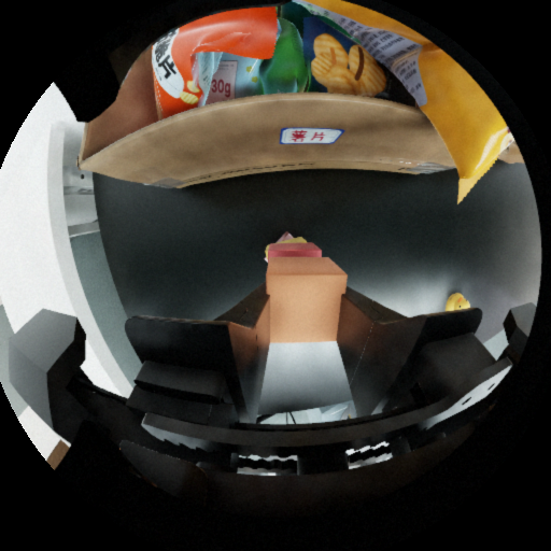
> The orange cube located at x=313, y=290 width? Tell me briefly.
Width-wise, the orange cube located at x=313, y=290 comes in at 31 mm.
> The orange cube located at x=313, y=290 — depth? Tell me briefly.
The range from the camera to the orange cube located at x=313, y=290 is 86 mm.
